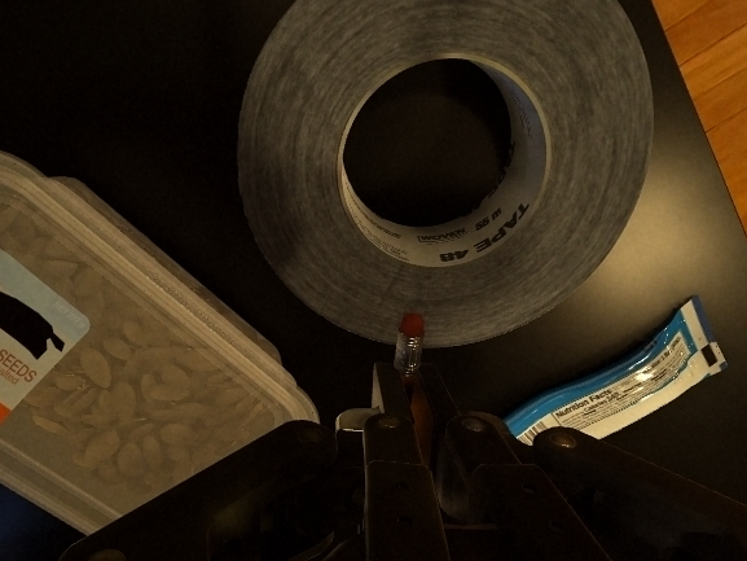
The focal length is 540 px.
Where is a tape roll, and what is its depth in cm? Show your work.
Location: (310, 201)
Opposite edges: (237, 173), (646, 173)
Size in pixels = 646 − 237 = 409 px
Actual size ≈ 15.5 cm
Distance from the camera = focal length × actual size / size in pixels = 540 × 15.5 / 409 = 20.5 cm
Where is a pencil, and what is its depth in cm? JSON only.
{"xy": [412, 353], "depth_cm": 15.6}
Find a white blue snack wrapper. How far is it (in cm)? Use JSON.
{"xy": [689, 346], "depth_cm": 28.9}
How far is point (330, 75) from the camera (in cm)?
19.1
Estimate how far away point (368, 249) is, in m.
0.22
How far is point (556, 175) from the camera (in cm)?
20.3
